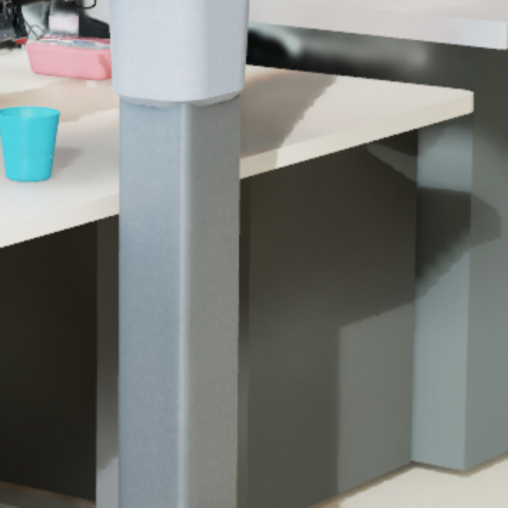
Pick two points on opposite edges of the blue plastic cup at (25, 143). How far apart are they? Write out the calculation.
Physical span ≈ 6.5 cm
Edge pixels: (1, 143), (55, 143)
Apparent span = 55 - 1 = 54 px
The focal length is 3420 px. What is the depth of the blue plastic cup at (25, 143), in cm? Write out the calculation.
Depth = focal length × physical span / apparent span = 3420 × 6.5 / 54 = 411.7 cm
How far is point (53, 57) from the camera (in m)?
4.838
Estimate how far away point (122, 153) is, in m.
3.970
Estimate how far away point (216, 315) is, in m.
4.006
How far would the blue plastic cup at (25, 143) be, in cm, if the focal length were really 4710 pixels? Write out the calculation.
Depth = focal length × physical span / apparent span = 4710 × 6.5 / 54 = 566.9 cm
